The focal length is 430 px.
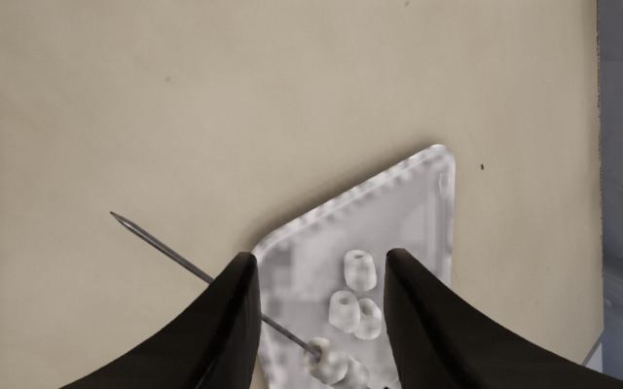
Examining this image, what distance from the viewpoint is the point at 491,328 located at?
75 millimetres

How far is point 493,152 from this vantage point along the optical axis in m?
0.389

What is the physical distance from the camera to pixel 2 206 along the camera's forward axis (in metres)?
0.169

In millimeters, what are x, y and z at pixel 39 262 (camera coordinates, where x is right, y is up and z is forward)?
(-117, -29, 185)

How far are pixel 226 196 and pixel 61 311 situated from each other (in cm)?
9.3

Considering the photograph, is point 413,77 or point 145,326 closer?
point 145,326

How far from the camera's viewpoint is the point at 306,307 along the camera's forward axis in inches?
11.55

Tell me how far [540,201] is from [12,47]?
19.95 inches

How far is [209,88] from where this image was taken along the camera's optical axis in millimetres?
205

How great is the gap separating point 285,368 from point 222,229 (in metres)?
0.127

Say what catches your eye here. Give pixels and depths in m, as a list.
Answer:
- metal skewer [143, 236]: 0.130 m
- white hollow cylinder [331, 359]: 0.217 m

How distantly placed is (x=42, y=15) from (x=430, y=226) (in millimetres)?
298

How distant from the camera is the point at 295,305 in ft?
0.941

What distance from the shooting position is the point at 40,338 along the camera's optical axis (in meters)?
0.196

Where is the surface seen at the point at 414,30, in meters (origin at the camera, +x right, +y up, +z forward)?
(0.066, 0.105, 0.275)

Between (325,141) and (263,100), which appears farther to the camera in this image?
(325,141)

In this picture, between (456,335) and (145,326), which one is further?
(145,326)

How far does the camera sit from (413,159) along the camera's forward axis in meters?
0.298
